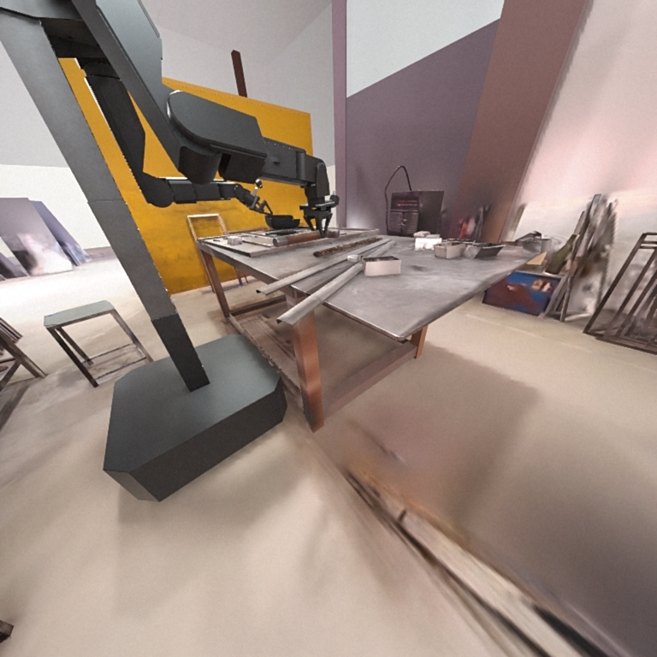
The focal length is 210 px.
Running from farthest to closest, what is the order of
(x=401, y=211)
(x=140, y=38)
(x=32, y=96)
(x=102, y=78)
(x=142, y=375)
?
1. (x=401, y=211)
2. (x=142, y=375)
3. (x=102, y=78)
4. (x=32, y=96)
5. (x=140, y=38)

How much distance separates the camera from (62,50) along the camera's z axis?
1.666 feet

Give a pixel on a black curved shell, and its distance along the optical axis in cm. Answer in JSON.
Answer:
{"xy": [270, 220], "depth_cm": 166.8}

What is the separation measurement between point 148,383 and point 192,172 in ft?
3.094

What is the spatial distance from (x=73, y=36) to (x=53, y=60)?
15.7cm

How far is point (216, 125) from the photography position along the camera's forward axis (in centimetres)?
38.0

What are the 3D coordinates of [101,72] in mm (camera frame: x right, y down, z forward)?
(-665, -750, 603)

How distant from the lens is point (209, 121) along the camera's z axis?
372 mm

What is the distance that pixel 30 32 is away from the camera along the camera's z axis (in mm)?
409

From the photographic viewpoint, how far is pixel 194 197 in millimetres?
868

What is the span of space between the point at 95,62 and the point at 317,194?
740mm

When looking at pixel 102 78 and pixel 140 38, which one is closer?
pixel 140 38

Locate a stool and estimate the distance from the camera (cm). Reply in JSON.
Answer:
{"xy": [54, 321], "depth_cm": 113.8}

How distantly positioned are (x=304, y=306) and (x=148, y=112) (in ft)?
1.433

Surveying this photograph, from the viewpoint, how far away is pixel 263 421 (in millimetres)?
894

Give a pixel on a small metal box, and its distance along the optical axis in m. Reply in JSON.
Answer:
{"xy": [374, 264], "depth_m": 0.576}

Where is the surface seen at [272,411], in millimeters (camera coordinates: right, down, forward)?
(-247, 364, 907)

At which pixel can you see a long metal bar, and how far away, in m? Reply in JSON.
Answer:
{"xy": [291, 317], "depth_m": 0.373}

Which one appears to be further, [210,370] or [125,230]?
[210,370]

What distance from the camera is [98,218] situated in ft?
1.803

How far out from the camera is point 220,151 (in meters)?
0.394
